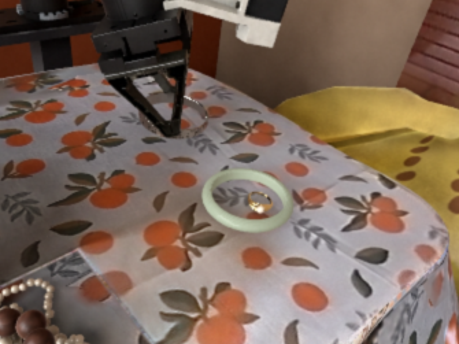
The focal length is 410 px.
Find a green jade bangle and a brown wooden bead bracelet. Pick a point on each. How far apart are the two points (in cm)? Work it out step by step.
Green jade bangle: at (244, 224), depth ~ 30.6 cm
Brown wooden bead bracelet: at (11, 321), depth ~ 21.1 cm
Difference across the image ~ 13.1 cm
Depth difference = 30.6 - 21.1 = 9.5 cm
Straight-line distance = sqrt(difference across the image**2 + depth difference**2) = sqrt(13.1**2 + 9.5**2) = 16.2 cm
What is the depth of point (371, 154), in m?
0.594
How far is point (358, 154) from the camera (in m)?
0.598
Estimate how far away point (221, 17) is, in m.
0.312
